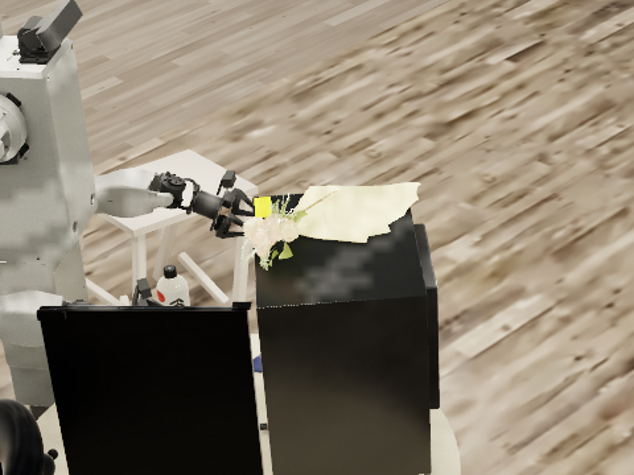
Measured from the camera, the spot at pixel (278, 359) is ten feet away.
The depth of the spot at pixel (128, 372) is ten feet.
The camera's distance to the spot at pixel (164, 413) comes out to ten feet.
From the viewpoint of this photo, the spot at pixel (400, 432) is eleven feet away.
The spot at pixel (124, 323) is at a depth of ten feet.
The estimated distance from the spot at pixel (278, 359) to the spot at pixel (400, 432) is one foot.
